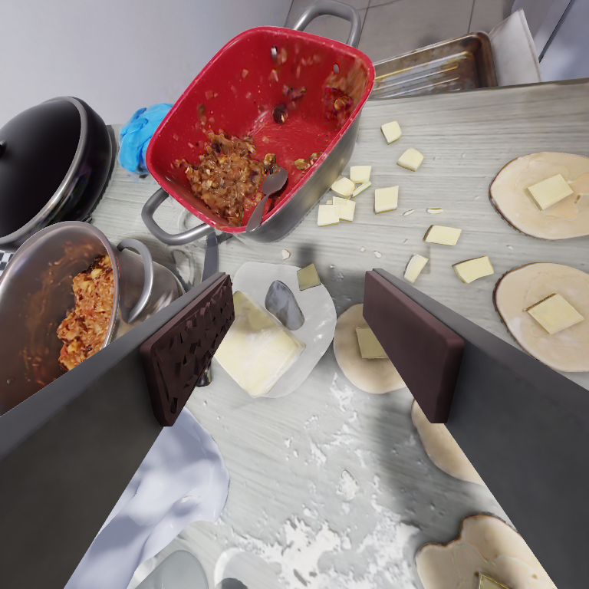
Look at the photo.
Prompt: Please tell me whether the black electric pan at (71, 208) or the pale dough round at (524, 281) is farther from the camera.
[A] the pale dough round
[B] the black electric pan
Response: B

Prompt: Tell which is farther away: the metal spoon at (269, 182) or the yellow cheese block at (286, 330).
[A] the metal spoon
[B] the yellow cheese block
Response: A

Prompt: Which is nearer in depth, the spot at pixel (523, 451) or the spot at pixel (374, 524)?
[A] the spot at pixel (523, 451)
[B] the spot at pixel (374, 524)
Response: A

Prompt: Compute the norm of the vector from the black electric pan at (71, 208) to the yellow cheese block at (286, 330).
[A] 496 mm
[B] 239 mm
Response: A

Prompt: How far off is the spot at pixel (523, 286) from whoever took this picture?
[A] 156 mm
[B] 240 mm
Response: B

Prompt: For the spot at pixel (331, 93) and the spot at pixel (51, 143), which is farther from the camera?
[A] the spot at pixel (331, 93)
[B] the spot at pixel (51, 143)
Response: B

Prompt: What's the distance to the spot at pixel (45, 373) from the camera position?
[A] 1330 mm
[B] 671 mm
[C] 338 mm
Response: C

